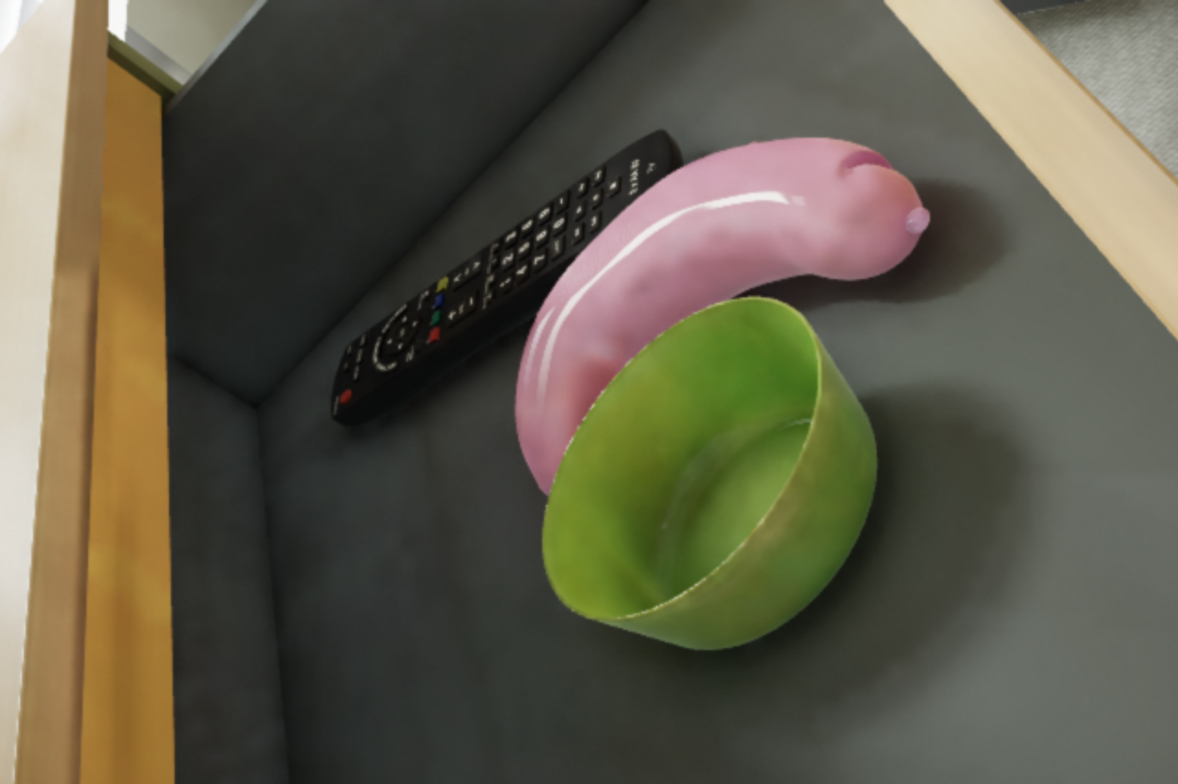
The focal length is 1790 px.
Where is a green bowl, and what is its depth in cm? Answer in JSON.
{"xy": [750, 393], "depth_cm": 62.5}
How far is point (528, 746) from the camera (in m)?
0.64
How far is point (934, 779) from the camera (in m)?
0.49
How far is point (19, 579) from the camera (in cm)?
47.3
